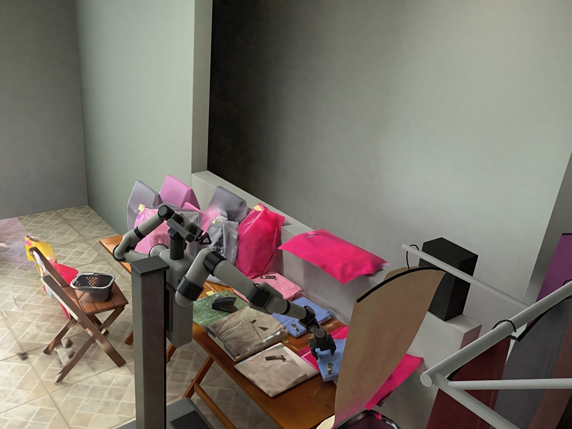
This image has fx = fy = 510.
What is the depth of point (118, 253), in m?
2.39
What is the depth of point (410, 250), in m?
1.41
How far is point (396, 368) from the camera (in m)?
2.26
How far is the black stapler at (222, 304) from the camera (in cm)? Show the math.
Real span ~ 11.8 cm
Edge pixels: (211, 304), (234, 304)
Span in pixels = 234 - 211 = 23 px
Depth = focal length * real span / span in pixels = 510 * 11.8 / 23 = 261.7 cm
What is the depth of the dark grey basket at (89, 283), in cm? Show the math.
Real span ~ 23.7 cm
Edge pixels: (70, 285), (111, 289)
Span in pixels = sqrt((111 - 70)**2 + (289 - 285)**2) = 41 px
Depth = focal length * real span / span in pixels = 510 * 23.7 / 41 = 294.8 cm
